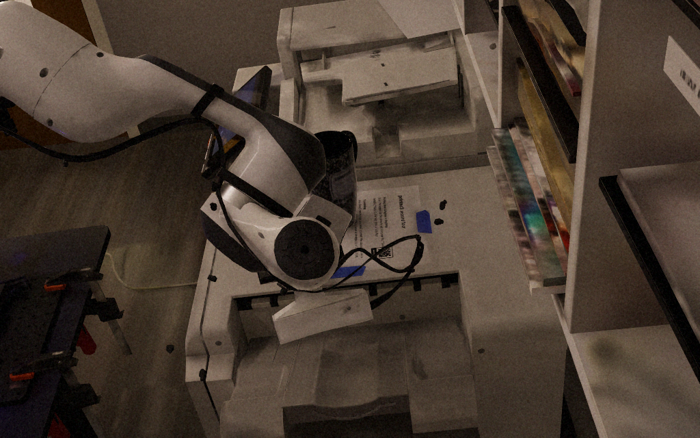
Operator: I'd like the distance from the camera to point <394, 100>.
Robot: About 1.55 m.
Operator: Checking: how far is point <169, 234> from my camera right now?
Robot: About 3.00 m.
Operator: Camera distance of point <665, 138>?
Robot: About 0.41 m.
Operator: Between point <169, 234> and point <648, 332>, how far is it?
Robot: About 2.67 m.
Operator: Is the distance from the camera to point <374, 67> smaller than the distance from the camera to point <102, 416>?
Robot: Yes.
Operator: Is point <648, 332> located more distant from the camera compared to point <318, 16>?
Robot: No.
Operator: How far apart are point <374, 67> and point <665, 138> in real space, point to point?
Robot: About 1.10 m.
